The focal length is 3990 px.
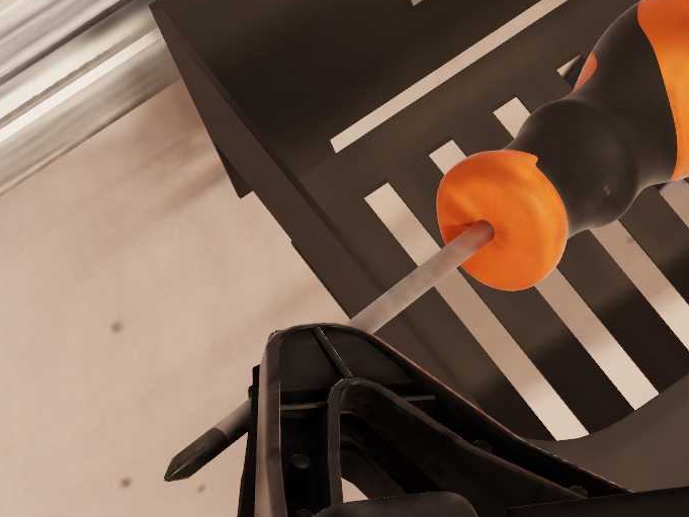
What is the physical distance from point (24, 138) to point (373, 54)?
0.218 feet

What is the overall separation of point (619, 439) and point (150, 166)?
0.179 meters

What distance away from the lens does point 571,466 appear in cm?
49.6

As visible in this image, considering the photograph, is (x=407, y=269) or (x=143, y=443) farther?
(x=143, y=443)

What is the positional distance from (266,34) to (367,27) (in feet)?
0.070

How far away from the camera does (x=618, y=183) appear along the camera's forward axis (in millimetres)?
559

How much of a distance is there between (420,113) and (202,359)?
116 millimetres

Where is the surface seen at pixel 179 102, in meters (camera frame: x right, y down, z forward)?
(-0.033, -0.031, 0.796)

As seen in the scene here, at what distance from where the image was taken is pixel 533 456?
0.501 meters

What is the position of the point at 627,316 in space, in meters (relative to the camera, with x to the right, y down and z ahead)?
(0.051, 0.010, 0.717)

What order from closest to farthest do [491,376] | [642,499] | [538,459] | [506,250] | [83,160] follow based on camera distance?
[642,499]
[538,459]
[506,250]
[491,376]
[83,160]

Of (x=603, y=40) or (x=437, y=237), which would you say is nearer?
(x=603, y=40)

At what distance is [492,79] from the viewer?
29.10 inches

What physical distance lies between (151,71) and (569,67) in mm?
151

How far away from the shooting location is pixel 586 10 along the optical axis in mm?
744

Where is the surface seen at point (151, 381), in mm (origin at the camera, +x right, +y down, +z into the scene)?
(-40, 26, 829)

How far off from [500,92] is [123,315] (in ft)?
0.380

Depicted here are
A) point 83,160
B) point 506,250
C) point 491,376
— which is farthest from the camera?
point 83,160

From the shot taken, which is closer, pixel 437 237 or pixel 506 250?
pixel 506 250

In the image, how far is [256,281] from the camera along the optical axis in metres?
0.830

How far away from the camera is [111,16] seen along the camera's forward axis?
0.720 m

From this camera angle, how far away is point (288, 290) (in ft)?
2.743

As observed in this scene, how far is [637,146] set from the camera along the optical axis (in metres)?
0.562
